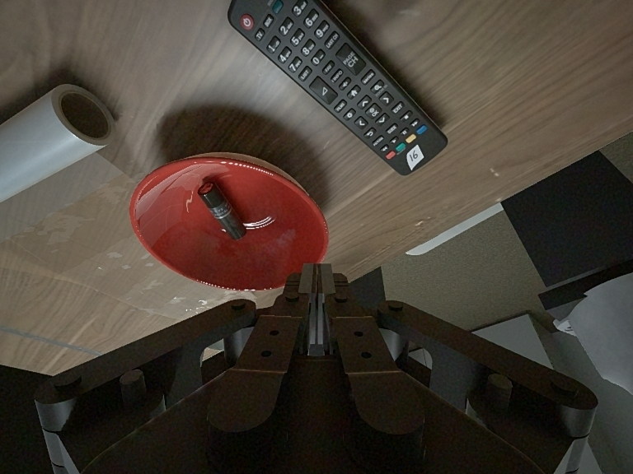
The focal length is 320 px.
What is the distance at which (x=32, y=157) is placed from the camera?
0.747 feet

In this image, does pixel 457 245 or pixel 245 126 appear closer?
pixel 245 126

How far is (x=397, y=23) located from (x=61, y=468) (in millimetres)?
251

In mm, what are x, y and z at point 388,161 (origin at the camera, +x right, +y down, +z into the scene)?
(57, -59, 251)

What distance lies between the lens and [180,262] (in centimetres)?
31.1

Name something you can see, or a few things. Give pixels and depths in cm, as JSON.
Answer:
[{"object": "black tv remote", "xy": [369, 102], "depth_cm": 21.7}, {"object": "cling film roll", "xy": [83, 120], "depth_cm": 24.6}, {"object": "small black cylinder", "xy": [204, 191], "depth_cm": 27.5}]

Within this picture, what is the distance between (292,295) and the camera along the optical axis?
0.372ft

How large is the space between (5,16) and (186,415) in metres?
0.280

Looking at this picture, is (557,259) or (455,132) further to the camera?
(557,259)

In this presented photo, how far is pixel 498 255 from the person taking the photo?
1.725 metres

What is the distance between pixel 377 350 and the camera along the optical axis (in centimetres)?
7.7

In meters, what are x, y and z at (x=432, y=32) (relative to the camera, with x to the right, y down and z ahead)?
(0.074, -0.131, 0.204)

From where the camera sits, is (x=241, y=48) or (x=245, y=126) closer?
(x=241, y=48)

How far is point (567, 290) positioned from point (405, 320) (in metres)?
0.431

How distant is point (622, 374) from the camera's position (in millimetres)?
361

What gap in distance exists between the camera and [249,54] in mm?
216

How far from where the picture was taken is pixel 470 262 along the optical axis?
1.772 metres

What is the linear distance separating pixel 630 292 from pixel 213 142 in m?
0.471
